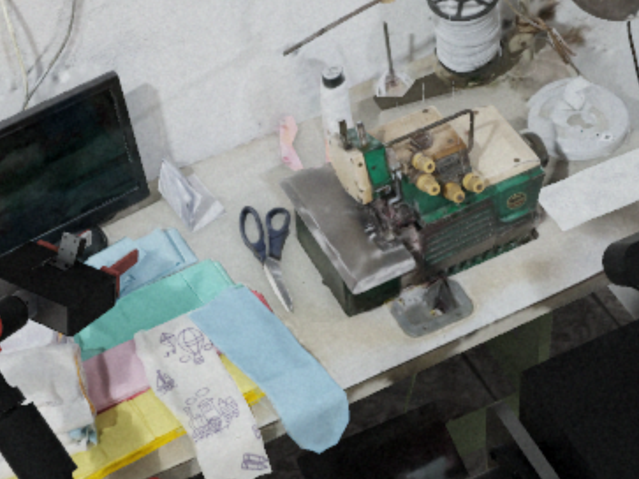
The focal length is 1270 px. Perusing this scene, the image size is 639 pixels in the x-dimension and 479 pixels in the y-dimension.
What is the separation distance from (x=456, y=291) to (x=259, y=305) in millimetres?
290

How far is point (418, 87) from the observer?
212.4 centimetres

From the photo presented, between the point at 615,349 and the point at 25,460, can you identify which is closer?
the point at 615,349

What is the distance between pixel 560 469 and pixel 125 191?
0.952m

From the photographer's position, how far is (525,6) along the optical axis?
2083mm

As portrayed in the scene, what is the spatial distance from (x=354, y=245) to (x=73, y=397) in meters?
0.439

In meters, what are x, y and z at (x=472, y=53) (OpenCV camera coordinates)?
(0.247, -0.300, 2.040)

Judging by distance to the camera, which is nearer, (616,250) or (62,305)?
(616,250)

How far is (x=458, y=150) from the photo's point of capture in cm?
179.2

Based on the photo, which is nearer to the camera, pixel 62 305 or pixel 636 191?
pixel 62 305

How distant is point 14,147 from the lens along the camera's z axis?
1797 millimetres

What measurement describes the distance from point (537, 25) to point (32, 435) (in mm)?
1106

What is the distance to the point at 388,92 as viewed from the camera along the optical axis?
2.091 metres

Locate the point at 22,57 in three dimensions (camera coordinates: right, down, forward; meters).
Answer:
(-0.419, -0.257, 1.781)

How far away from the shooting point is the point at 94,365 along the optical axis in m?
1.808

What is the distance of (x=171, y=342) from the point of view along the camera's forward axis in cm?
182.3

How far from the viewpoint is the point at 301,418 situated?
1.755 m
